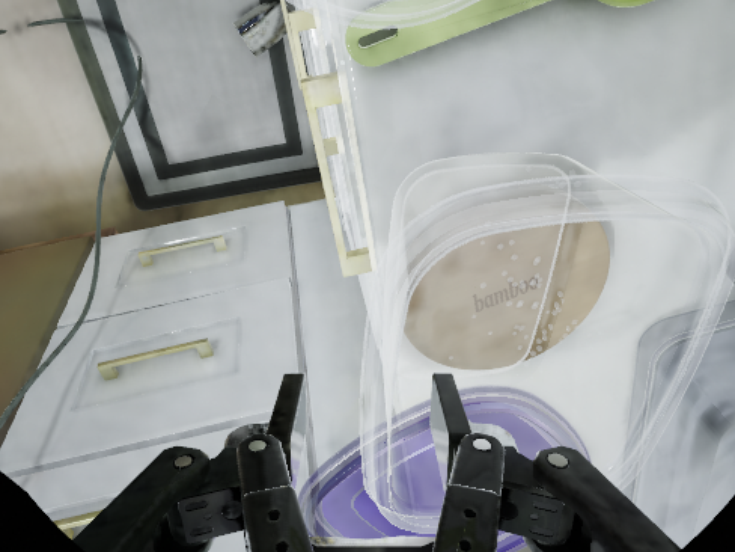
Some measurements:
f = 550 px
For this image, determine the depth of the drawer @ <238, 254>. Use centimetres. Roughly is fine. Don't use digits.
Ninety-five centimetres.
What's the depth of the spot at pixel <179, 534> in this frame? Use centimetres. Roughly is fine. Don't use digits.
Fourteen centimetres.
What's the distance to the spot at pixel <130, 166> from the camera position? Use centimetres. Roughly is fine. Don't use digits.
One hundred twelve centimetres.
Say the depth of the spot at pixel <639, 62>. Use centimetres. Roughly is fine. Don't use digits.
Twenty-one centimetres.
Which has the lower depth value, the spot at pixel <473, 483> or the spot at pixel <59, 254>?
The spot at pixel <473, 483>.
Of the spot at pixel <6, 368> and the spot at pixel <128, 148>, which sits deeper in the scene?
The spot at pixel <128, 148>.
